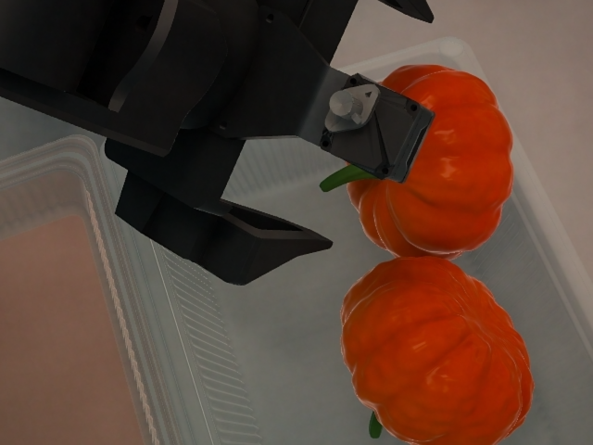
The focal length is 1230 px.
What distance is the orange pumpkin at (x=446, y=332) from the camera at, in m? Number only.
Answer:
0.473
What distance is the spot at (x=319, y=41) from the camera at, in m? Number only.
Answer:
0.436
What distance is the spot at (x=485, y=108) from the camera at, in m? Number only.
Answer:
0.526
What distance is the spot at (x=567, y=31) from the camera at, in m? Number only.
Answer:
0.651
